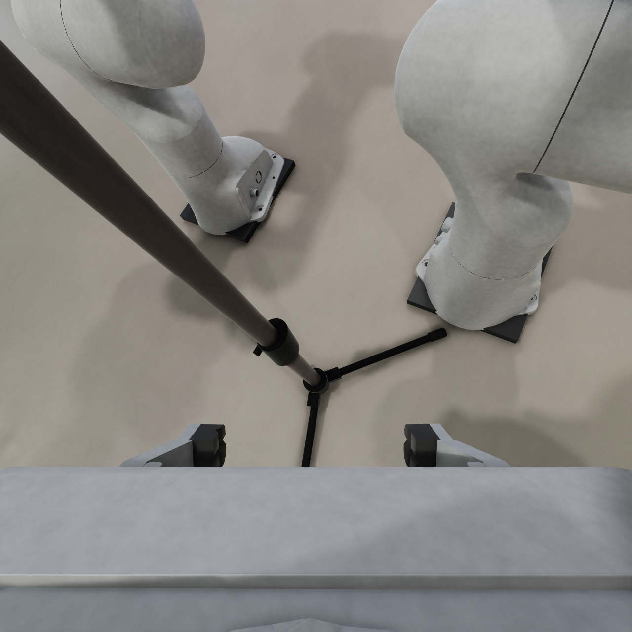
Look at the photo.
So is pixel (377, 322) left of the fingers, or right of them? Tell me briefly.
Right, judging by the image.

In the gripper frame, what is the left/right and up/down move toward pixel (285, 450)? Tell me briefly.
Roughly 1.8 inches to the left and 8.2 inches down.

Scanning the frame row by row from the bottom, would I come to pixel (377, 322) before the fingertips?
No.

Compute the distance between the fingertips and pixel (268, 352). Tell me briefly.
About 7.0 inches from pixel (268, 352).

